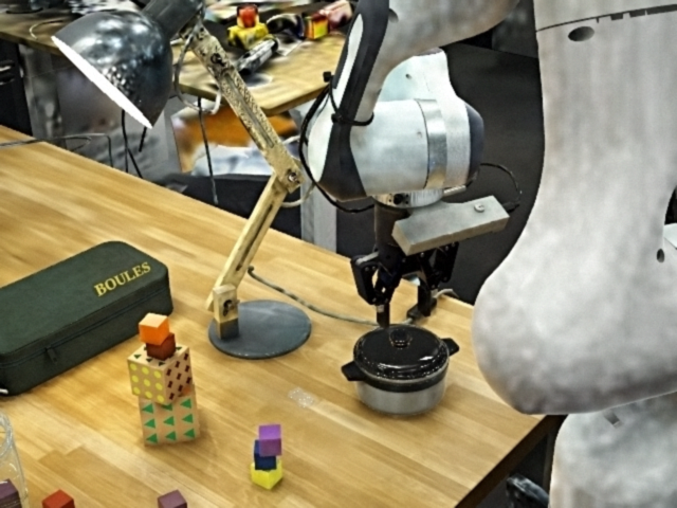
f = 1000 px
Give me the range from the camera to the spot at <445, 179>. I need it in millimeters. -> Around 1041 mm
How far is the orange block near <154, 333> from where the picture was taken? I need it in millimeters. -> Around 1166 mm
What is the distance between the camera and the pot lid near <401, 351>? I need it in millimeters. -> Around 1282 mm
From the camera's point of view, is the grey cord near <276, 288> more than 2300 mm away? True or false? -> False
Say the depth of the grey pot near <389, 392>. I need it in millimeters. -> Around 1263 mm
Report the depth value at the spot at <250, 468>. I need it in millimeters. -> Around 1205 mm
